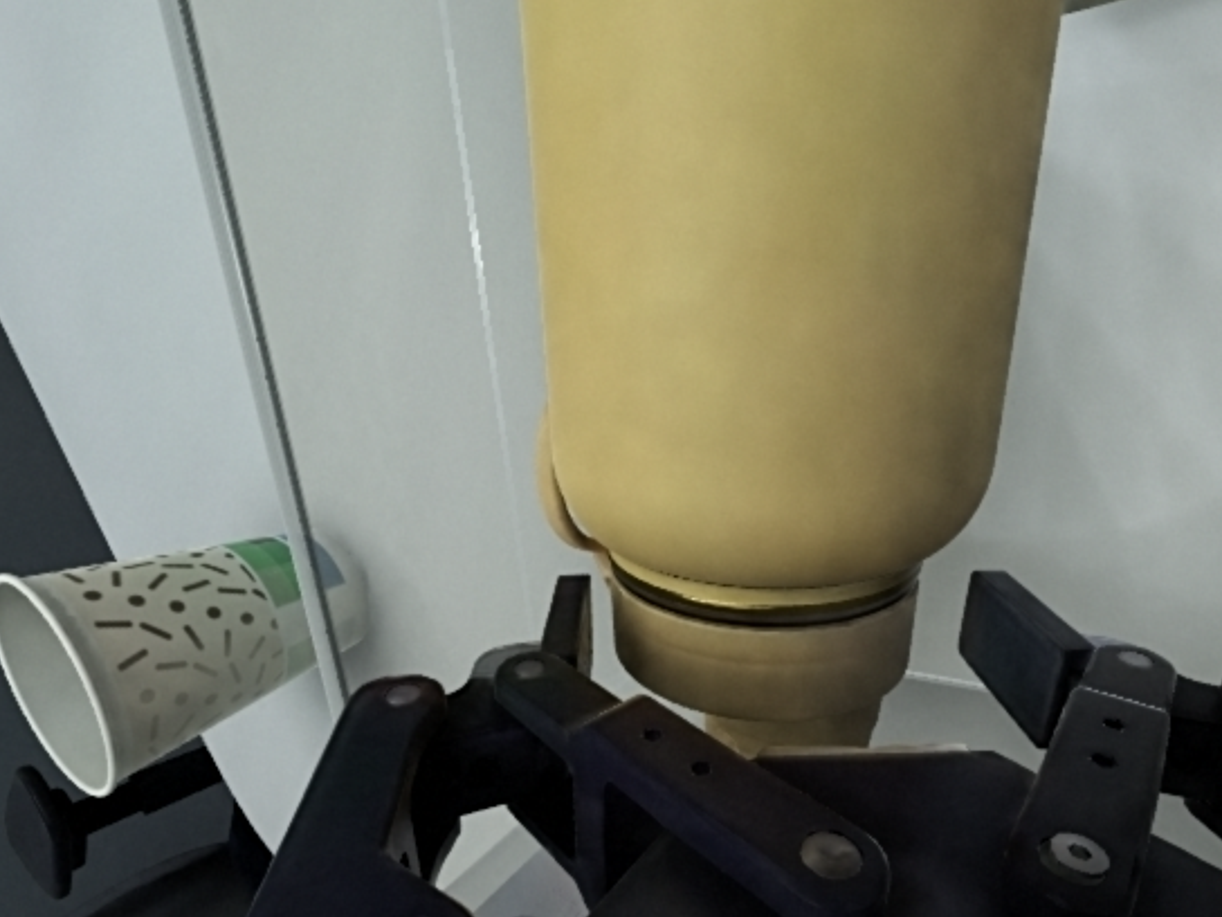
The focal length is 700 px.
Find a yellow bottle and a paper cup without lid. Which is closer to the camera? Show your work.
Yellow bottle: at (760, 432), depth ≈ 10.6 cm
Paper cup without lid: at (131, 643), depth ≈ 24.5 cm
Comparison: 10.6 < 24.5
Answer: yellow bottle
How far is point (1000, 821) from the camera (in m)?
0.084
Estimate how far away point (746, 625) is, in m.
0.130
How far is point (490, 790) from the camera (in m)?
0.110
